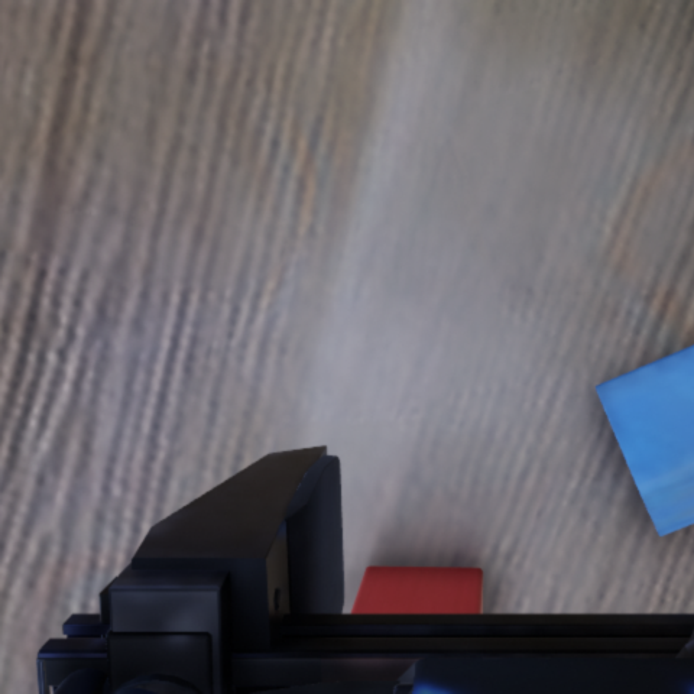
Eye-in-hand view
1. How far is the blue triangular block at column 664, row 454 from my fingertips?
81 millimeters.
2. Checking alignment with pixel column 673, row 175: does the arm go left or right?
Right.
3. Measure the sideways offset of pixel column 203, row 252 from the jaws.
68 millimeters left.
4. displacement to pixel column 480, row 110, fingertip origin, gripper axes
4 millimeters left, 67 millimeters up, 89 millimeters forward.
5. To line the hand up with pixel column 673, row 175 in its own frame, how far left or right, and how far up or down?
39 millimeters right, 53 millimeters up.
